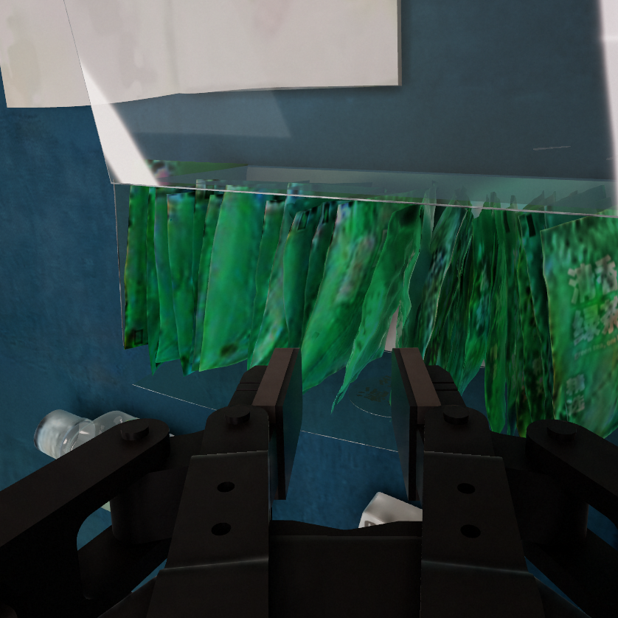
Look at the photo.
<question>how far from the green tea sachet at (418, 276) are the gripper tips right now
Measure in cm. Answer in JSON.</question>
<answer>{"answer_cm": 10}</answer>
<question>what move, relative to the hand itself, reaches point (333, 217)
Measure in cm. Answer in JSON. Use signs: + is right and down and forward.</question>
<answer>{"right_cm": -1, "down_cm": -3, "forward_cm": 10}</answer>
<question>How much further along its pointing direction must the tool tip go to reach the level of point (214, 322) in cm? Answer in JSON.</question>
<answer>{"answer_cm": 12}</answer>
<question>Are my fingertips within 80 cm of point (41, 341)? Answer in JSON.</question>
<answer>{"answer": true}</answer>
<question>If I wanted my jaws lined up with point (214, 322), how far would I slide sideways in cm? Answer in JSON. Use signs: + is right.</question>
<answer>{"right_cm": -7}</answer>
